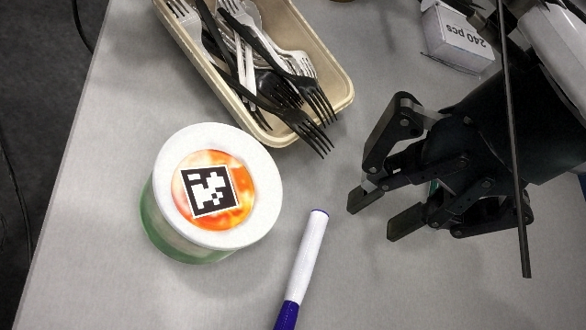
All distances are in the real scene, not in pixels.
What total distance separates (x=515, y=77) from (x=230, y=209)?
8.05 inches

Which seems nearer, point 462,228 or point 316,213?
point 462,228

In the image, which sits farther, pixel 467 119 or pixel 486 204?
pixel 486 204

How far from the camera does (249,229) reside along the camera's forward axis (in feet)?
1.093

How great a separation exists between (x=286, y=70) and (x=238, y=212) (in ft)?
0.683

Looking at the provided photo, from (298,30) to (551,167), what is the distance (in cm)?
31.7

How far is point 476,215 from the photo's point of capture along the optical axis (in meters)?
0.348

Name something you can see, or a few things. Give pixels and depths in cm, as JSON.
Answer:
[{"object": "black plastic fork", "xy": [267, 85], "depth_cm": 46.3}, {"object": "green tub", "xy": [187, 244], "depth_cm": 32.6}, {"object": "thick white marker", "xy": [313, 228], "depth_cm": 42.4}, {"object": "round container", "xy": [229, 189], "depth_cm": 32.8}]

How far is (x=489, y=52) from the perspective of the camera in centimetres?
70.8

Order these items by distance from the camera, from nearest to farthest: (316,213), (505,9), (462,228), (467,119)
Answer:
(467,119) < (505,9) < (462,228) < (316,213)

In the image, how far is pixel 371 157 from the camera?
12.10 inches

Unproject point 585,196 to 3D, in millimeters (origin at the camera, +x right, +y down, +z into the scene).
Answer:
(730, 78, 1103)

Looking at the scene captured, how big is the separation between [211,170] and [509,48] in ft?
0.688

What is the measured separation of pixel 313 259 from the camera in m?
0.409

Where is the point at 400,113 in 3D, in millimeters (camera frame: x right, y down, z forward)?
(68, -32, 278)

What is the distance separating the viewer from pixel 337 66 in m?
0.486

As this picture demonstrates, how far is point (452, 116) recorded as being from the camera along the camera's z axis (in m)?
0.281

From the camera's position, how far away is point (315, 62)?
49.6 centimetres
